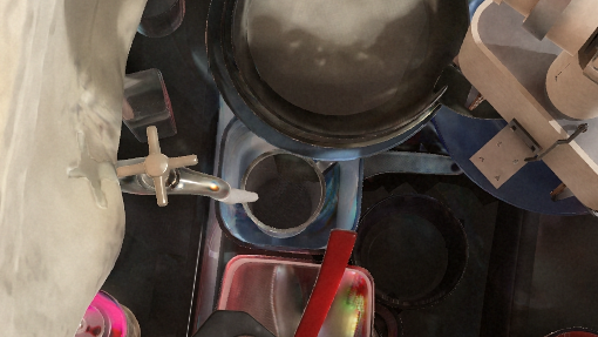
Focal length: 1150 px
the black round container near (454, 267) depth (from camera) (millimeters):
1139
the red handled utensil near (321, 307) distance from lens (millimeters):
1034
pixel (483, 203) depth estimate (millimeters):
1174
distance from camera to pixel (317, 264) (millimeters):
1044
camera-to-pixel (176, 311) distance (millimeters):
1053
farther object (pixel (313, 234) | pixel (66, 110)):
pixel (313, 234)
